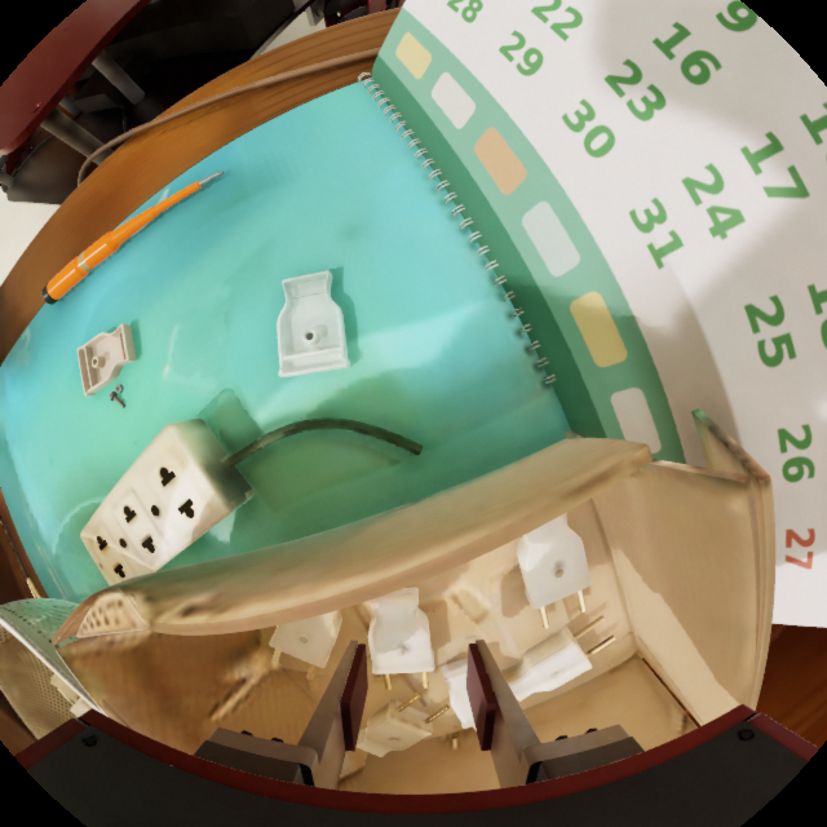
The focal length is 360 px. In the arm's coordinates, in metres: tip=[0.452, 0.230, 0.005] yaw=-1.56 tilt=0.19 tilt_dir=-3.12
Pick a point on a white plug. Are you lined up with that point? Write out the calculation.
White plug: at (393, 635)
Spot straight below the gripper: (416, 647)
Offset right in the picture ≈ -0.010 m
Offset up in the picture ≈ 0.007 m
Picture right, in the arm's axes = (cos(yaw), sin(yaw)) = (cos(-1.56), sin(-1.56)) = (0.011, -1.000)
Picture up, in the arm's axes = (-sin(yaw), cos(yaw)) = (1.000, 0.011)
Move = offset right × picture right + offset up × picture up = -0.010 × (0.011, -1.000) + 0.007 × (1.000, 0.011) = (0.007, 0.010) m
New position = tip + move = (0.452, 0.230) + (0.007, 0.010) = (0.459, 0.240) m
Distance to move = √(0.007² + 0.010²) = 0.012 m
Lined up (within 0.02 m)? 0.012 < 0.02, so yes
